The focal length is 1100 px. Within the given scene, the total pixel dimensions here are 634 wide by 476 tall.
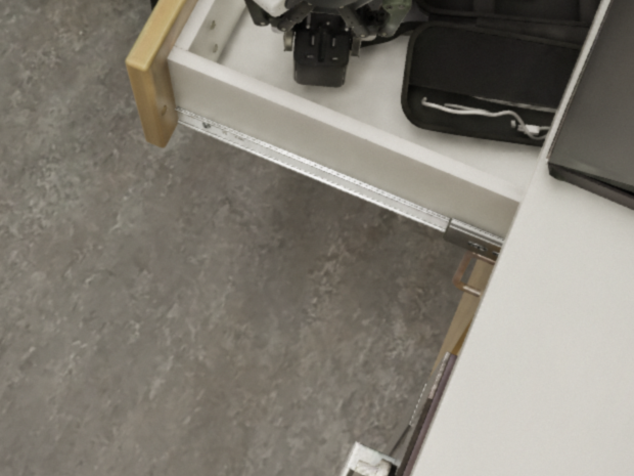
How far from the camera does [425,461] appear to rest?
76.0 cm

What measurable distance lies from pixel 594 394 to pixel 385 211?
0.991 m

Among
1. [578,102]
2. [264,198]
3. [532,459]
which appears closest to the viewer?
[532,459]

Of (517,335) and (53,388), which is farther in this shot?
(53,388)

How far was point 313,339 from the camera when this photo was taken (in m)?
1.679

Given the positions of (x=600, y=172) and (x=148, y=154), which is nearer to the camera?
(x=600, y=172)

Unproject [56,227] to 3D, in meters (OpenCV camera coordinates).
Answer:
(-0.403, -0.016, 1.726)

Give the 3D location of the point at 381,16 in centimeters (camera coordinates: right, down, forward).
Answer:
(5.6, -19.0, 94.7)

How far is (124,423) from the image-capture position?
5.333ft

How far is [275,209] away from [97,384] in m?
0.384

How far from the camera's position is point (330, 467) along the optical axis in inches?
63.50

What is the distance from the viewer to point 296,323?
1.686 m

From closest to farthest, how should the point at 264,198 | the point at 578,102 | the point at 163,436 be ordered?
the point at 578,102
the point at 163,436
the point at 264,198

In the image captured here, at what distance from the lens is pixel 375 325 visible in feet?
5.544

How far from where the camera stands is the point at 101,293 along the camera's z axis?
66.63 inches

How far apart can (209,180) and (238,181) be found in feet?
0.154

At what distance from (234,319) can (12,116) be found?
0.493 meters

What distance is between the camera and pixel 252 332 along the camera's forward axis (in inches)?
66.12

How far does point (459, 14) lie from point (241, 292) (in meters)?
0.788

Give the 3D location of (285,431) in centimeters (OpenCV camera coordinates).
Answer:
(-4.6, 28.7, 162.9)

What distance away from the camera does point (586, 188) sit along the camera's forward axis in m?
0.832

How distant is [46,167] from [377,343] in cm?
59.3

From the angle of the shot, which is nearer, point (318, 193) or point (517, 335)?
point (517, 335)
